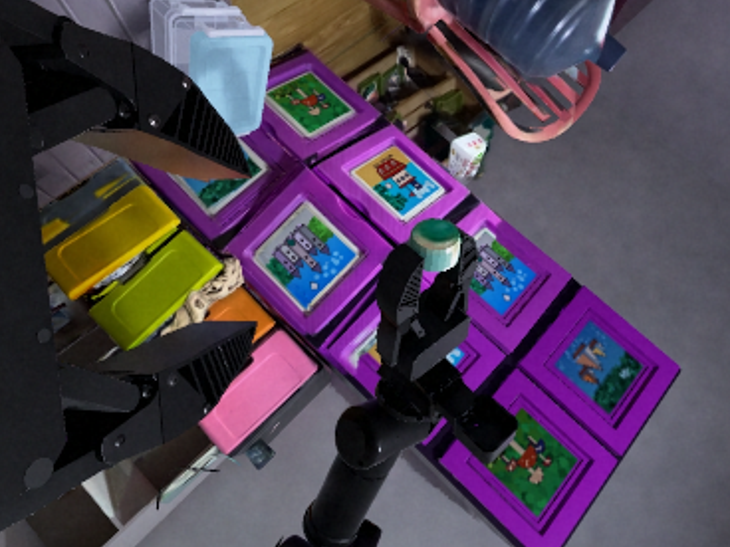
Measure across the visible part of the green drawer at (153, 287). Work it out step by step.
Physical size: about 15.0 cm
Opposite edges: (138, 269), (174, 312)
Size in pixels = sqrt((174 - 138)^2 + (312 - 269)^2) = 56 px
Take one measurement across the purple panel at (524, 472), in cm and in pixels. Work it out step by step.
Physical size: about 32.3 cm
Opposite edges: (489, 511), (573, 420)
Size in pixels = sqrt((573 - 489)^2 + (511 - 420)^2) = 124 px
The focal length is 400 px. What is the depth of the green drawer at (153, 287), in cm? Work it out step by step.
Distance = focal length * physical size / size in pixels = 400 * 15.0 / 56 = 107.1 cm
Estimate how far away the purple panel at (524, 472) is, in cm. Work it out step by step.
Distance = focal length * physical size / size in pixels = 400 * 32.3 / 124 = 104.2 cm
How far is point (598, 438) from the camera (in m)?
1.081
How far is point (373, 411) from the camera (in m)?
0.487
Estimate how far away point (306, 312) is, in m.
1.081
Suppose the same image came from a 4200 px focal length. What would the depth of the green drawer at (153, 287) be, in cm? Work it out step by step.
Distance = focal length * physical size / size in pixels = 4200 * 15.0 / 56 = 1125.0 cm
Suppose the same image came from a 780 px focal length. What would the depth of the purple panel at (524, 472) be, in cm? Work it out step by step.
Distance = focal length * physical size / size in pixels = 780 * 32.3 / 124 = 203.2 cm
